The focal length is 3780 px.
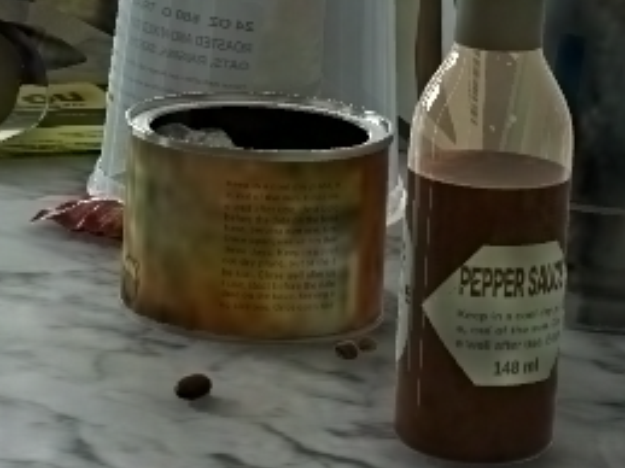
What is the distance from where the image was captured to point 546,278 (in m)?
1.058

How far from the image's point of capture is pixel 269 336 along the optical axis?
1173mm

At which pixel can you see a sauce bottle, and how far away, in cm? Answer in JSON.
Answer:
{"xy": [474, 206], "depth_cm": 104.6}

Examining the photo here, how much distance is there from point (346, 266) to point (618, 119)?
10.2cm

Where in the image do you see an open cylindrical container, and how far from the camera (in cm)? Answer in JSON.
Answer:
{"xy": [288, 256], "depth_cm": 116.8}

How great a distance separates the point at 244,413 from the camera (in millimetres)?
1106

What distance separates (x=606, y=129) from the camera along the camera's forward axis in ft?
3.957

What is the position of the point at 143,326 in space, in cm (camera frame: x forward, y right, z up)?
(118.8, -5.3, -2.9)

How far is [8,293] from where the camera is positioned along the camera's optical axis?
3.992 feet

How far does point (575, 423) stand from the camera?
1.116m

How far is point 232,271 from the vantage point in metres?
1.168

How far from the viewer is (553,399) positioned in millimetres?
1077

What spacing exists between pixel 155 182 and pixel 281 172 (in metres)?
0.042

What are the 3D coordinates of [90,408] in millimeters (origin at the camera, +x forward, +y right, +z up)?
(1102, -64, -51)

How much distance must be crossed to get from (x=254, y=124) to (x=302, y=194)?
82 mm
